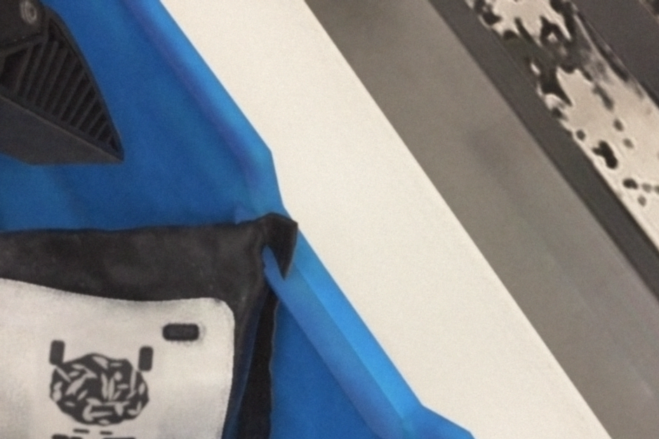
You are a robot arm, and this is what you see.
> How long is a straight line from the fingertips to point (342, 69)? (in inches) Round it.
I'd put it at 8 inches.
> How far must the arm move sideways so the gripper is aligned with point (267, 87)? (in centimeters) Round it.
2 centimeters to the right or so.
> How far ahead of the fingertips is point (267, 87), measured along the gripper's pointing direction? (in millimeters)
Around 113 millimeters forward.
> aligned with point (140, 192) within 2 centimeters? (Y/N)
N
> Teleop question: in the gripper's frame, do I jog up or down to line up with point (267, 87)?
Shift up.
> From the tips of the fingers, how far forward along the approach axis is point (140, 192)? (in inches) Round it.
1 inch more.
